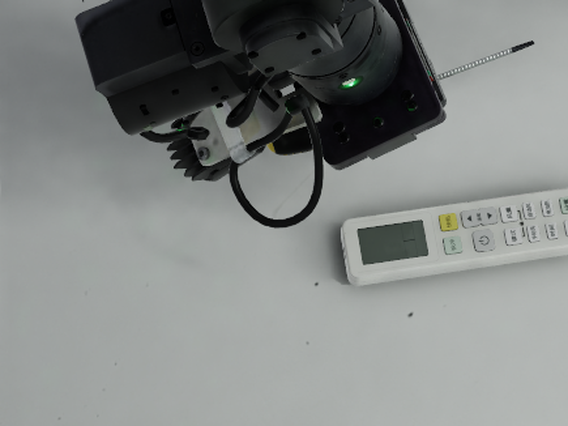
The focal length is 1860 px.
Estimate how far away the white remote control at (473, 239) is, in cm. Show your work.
Physical span ≈ 3.8 cm
Edge pixels: (468, 202), (478, 267)
Apparent span = √((478 − 468)² + (267 − 202)²) = 66 px
Depth = focal length × physical span ÷ apparent span = 1860 × 3.8 ÷ 66 = 107.1 cm
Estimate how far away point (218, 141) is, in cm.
95.4
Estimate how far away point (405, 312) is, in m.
1.062
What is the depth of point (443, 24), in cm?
111.1
